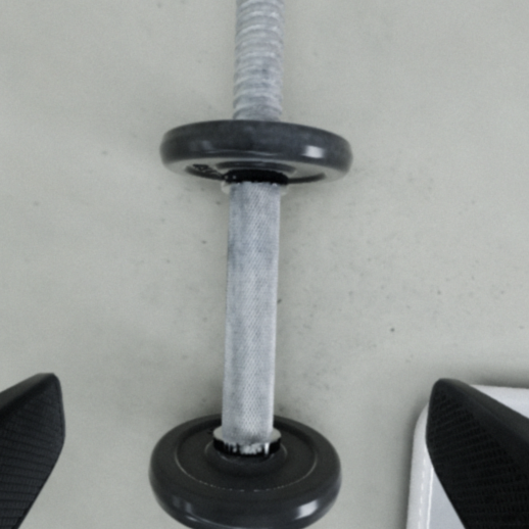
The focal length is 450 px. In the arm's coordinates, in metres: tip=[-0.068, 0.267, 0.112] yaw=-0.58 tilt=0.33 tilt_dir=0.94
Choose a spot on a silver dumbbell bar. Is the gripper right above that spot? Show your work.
Silver dumbbell bar: at (246, 320)
Spot straight below the gripper: (243, 359)
Gap right in the picture ≈ 0.001 m
Gap up in the picture ≈ 0.019 m
Picture right, in the arm's axes = (cos(yaw), sin(yaw)) = (cos(-0.58), sin(-0.58)) = (0.836, -0.548)
Picture up, in the arm's axes = (-sin(yaw), cos(yaw)) = (0.548, 0.836)
Move = gap right * picture right + gap up * picture up = 0.001 * (0.836, -0.548) + 0.019 * (0.548, 0.836) = (0.011, 0.015) m
Target = tip + move = (-0.068, 0.267) + (0.011, 0.015) = (-0.057, 0.282) m
Length of the move = sqrt(0.011^2 + 0.015^2) = 0.019 m
Lined up (within 0.02 m)? 0.019 < 0.02, so yes
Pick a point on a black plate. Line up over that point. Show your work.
Black plate: at (313, 489)
Spot straight below the gripper: (243, 359)
Gap right in the picture ≈ 0.030 m
Gap up in the picture ≈ -0.051 m
Picture right, in the arm's axes = (cos(yaw), sin(yaw)) = (cos(-0.58), sin(-0.58)) = (0.836, -0.548)
Picture up, in the arm's axes = (-sin(yaw), cos(yaw)) = (0.548, 0.836)
Move = gap right * picture right + gap up * picture up = 0.030 * (0.836, -0.548) + (-0.051) * (0.548, 0.836) = (-0.003, -0.059) m
Target = tip + move = (-0.068, 0.267) + (-0.003, -0.059) = (-0.071, 0.208) m
Length of the move = sqrt((-0.003)^2 + (-0.059)^2) = 0.059 m
Lined up before moving (within 0.02 m)? 0.059 >= 0.02, so no
